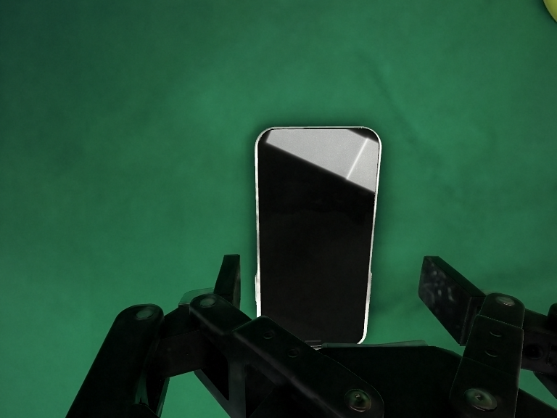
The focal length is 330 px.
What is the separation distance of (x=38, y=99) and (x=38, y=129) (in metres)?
0.017

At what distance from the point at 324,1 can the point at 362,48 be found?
0.104 feet

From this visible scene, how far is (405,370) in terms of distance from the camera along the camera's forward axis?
8.4 centimetres

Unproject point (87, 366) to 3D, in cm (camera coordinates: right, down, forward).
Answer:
(-13.3, 11.0, 23.2)

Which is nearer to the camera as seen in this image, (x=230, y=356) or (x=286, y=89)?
(x=230, y=356)

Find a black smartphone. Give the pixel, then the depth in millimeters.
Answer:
[324, 194], 196 millimeters

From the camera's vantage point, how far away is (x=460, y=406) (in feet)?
0.221

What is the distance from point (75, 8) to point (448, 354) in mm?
223

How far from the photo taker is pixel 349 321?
0.222m

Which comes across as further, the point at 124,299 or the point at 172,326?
the point at 124,299

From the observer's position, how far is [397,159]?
0.203 m

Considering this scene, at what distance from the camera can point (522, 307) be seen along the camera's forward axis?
110 mm

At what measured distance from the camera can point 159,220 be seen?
206 mm

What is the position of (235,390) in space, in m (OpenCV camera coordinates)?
(-0.012, 0.050, 0.092)

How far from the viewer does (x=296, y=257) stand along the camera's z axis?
20.7cm

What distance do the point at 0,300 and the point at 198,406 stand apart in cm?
15.1

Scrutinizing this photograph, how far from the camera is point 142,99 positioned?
0.186m

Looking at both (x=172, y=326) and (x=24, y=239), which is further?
(x=24, y=239)
